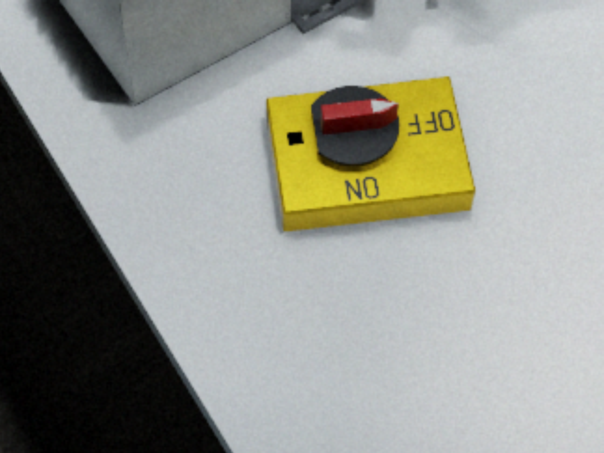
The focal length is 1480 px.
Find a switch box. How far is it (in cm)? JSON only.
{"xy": [353, 142], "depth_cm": 112.9}
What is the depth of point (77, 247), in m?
2.016
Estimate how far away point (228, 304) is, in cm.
112.0
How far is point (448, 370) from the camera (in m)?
1.080
